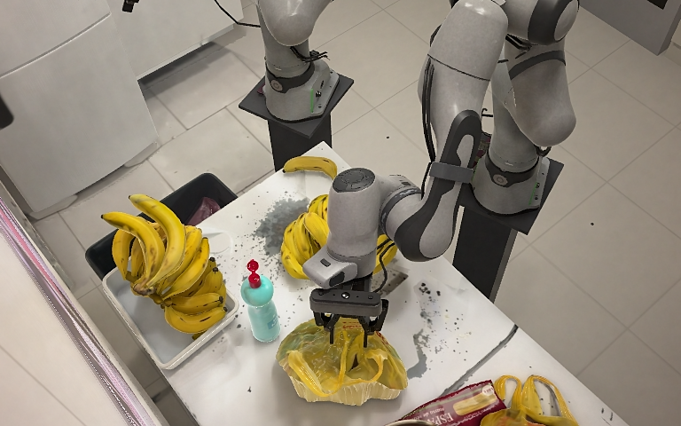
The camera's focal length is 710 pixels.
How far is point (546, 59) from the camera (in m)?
1.290
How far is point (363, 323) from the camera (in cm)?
130.3
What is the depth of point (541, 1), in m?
1.089
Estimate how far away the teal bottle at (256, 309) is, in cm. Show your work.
True size ≈ 5.8 cm
Edges: (247, 312), (274, 305)
Size in pixels = √((274 - 247)² + (312 - 305)²) = 28 px
Distance = focal length × true size / size in pixels = 710 × 5.8 / 28 = 147.1 cm
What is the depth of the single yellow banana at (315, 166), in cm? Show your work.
True size ≈ 12.9 cm
Edges: (286, 162), (336, 169)
Size in pixels = √((336 - 286)² + (169 - 162)²) = 50 px
Distance = focal length × true size / size in pixels = 710 × 12.9 / 50 = 183.2 cm
